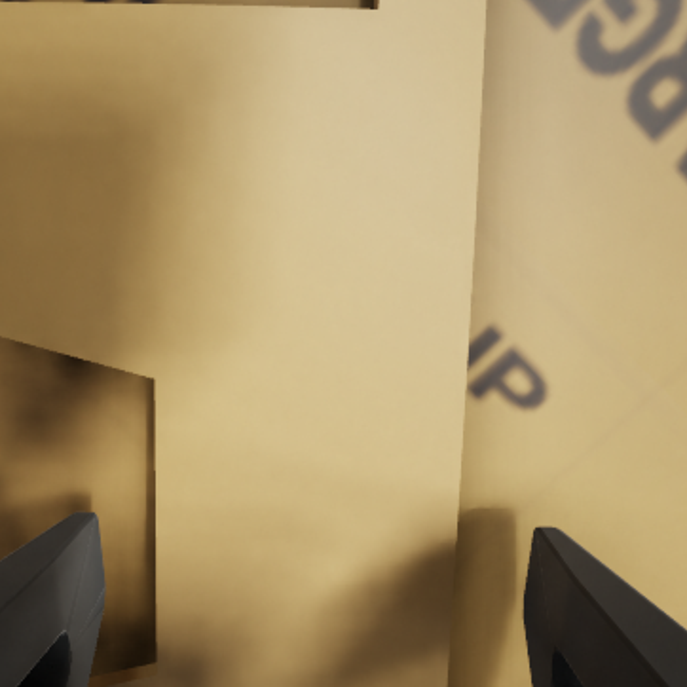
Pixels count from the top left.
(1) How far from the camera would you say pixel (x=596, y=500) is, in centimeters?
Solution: That's 12.3 cm.
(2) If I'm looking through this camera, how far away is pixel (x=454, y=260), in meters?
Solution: Maybe 0.108 m.
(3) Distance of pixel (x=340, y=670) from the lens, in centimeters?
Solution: Looks like 12.0 cm.
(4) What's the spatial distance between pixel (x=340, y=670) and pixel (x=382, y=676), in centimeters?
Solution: My estimate is 0.6 cm.
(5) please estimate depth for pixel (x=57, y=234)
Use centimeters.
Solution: I'd say 10.5 cm.
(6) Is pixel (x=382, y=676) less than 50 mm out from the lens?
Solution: No.
